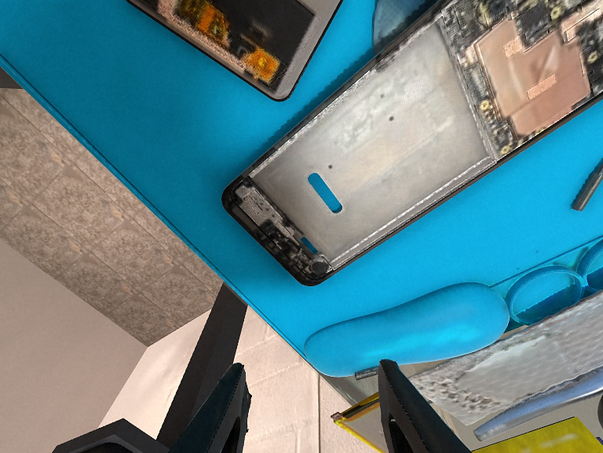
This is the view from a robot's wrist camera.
1. How far off is the bubble wrap pouch seen at [505, 364] from the hand's fingertips? In millimetres, please. Leave out the unit.
169
2. Tell me which way, left or right, the TCP should go for pixel [461, 8].
right
3. How far above or below the gripper's pointing line is pixel [132, 14] in the wrist camera image? In millimetres, please.
115 up
4. I'd like to know the vertical offset, gripper frame, from my fingers' line to pixel [293, 217]. In millimetres, please.
32 up
5. How far forward must the end effector still travel before its fingertips come level with pixel [461, 8]? In millimetres, please. Leave out the unit.
55
6. how far in front of the tool tip is pixel [293, 217], along the approach
In millimetres, please. Leave out the unit.
61
7. How far sideways must you move the gripper to be aligned with pixel [132, 14]? In millimetres, please.
68 to the left
